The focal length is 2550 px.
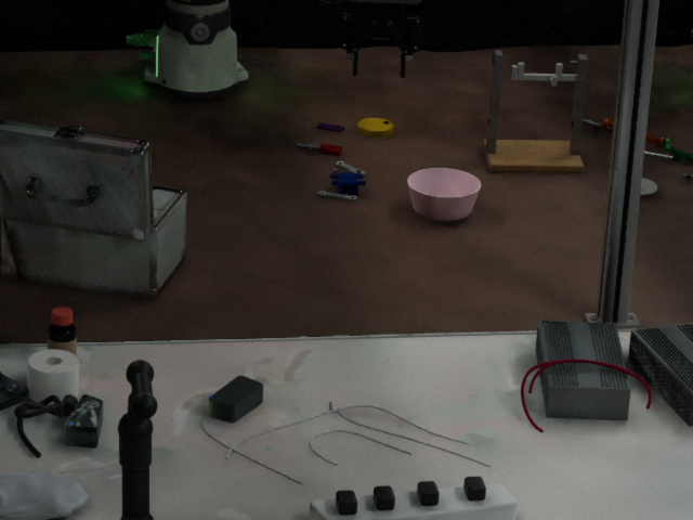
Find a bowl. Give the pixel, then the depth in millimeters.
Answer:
(439, 199), 4092 millimeters

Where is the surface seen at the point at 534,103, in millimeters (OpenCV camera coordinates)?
(339, -283, 4611)

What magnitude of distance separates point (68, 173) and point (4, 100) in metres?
0.846

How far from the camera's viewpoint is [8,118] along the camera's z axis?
14.551ft

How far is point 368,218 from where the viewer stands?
4.126 metres

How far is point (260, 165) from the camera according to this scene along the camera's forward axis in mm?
4302

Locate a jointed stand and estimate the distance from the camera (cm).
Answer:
(138, 506), 313.2 cm

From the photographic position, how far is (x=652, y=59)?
363.3 cm

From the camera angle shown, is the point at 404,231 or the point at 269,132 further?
the point at 269,132

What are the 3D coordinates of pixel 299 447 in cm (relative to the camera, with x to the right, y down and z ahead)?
(-6.3, 25.3, 343.8)

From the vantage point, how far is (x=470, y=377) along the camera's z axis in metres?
3.646

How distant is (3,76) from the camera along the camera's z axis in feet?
15.143

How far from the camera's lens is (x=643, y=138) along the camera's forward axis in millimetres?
3682

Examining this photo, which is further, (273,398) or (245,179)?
(245,179)

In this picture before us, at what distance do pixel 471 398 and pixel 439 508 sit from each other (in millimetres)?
365

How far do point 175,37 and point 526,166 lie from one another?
0.685 meters

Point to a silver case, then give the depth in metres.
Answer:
(49, 225), 3.763 metres

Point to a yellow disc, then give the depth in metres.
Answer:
(375, 127), 4.447 metres

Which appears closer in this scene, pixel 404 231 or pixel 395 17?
pixel 404 231

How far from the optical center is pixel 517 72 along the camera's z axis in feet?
14.101

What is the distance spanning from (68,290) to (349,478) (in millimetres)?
670
